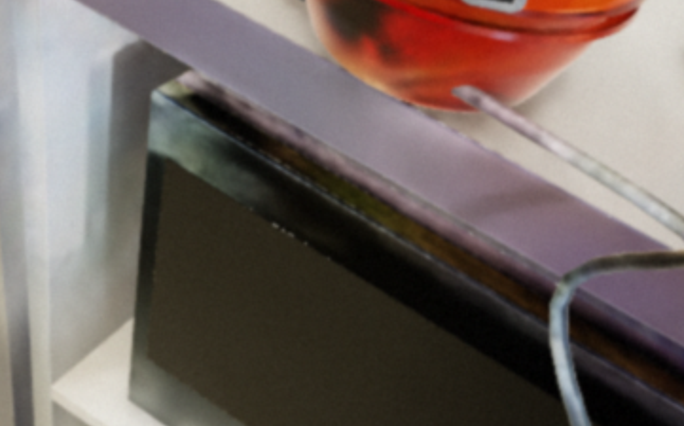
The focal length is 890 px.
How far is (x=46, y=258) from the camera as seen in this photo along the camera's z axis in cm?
62.6

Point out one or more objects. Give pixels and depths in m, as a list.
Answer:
- microwave door (368, 309): 0.513 m

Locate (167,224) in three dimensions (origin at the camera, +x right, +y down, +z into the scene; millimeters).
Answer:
(-113, 8, 575)

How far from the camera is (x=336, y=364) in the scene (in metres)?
0.553

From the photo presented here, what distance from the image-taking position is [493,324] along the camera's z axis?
46.9 centimetres

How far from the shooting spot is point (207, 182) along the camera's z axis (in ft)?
1.757

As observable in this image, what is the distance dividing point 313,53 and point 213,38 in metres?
0.054

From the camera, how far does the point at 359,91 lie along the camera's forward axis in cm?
38.5

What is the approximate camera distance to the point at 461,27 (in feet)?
1.048

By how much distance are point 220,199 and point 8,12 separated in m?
0.155

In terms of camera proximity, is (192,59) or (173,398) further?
(173,398)

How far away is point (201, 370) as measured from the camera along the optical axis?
2.092 feet

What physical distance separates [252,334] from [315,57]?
0.249 m

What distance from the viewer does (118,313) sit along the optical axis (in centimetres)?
76.6

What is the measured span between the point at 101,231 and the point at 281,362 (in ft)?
0.616

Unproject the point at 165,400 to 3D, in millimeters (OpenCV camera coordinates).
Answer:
(-139, 148, 688)
